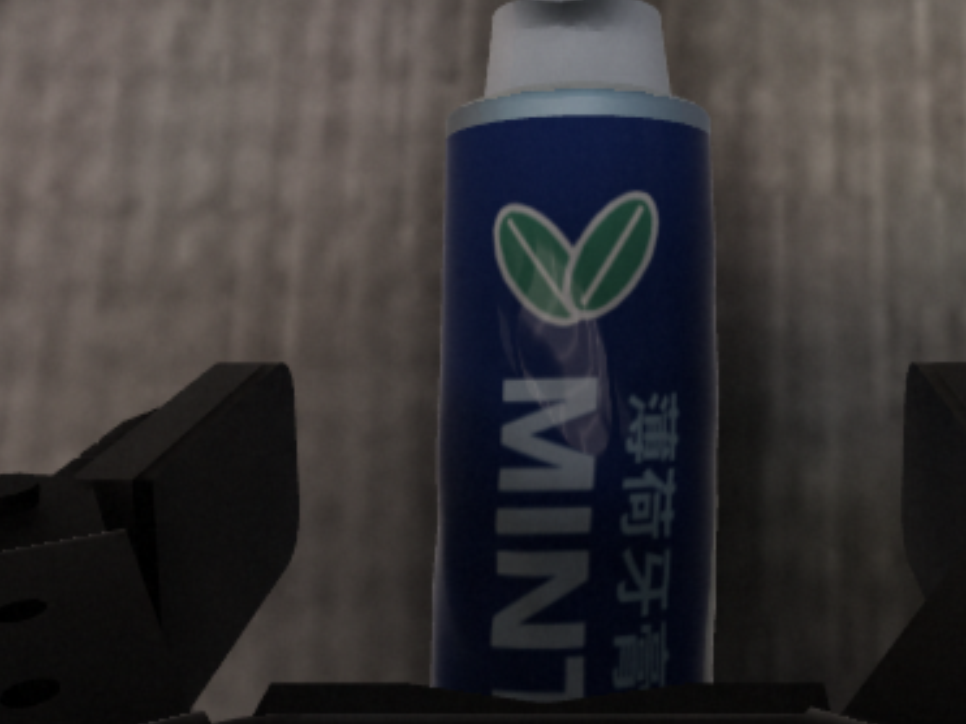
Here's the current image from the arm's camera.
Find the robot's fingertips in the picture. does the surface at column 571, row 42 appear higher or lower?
Higher.

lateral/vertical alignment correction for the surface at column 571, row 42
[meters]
Left: 0.005 m, then up: 0.043 m.

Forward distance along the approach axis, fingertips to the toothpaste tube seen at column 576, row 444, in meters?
0.015 m.

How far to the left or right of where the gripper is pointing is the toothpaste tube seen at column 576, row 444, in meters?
Left: 0.003 m.

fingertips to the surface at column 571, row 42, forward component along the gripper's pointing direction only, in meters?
0.037 m.

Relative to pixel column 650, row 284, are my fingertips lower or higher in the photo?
Lower.

